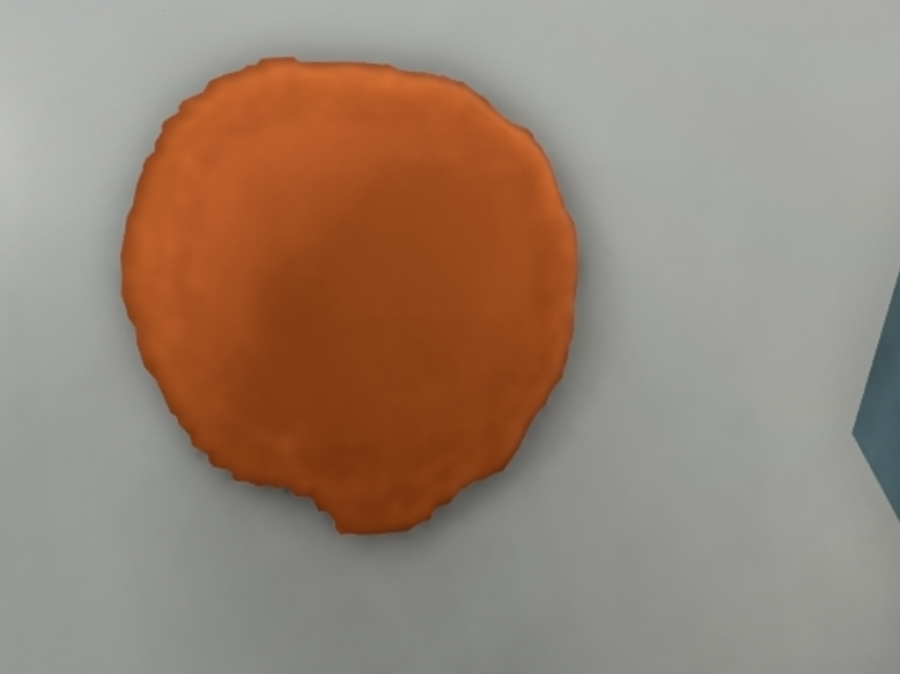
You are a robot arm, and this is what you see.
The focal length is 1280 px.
> How far into the scene is the orange disc, counting from the camera in cm? Leave out the unit.
12.2
> How broad is the orange disc in cm? Leave out the unit.
4.5
